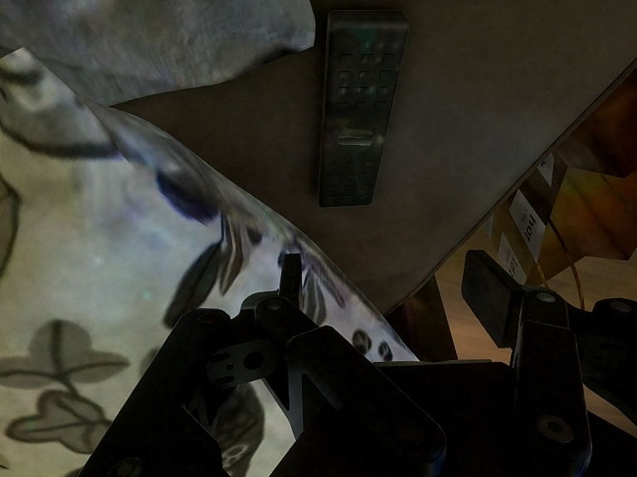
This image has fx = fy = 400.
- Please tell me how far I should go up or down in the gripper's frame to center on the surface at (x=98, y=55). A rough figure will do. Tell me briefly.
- It's 9cm up in the gripper's frame.
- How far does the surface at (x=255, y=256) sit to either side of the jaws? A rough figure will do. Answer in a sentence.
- Centering the tool tip on the surface at (x=255, y=256) calls for a sideways translation of 6cm to the left.
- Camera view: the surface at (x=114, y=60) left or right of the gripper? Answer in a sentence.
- For alignment with the surface at (x=114, y=60), the direction of travel is left.
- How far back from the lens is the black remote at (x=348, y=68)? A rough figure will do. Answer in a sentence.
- Relative to the camera, the black remote sits at a depth of 27cm.
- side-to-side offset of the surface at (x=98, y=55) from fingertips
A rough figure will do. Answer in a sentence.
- The left/right displacement of the surface at (x=98, y=55) relative to the tool tip is 16cm to the left.
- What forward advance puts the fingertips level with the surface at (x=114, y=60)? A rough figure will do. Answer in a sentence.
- Looking down the gripper's axis, the fingertips are behind the surface at (x=114, y=60) by 13cm.
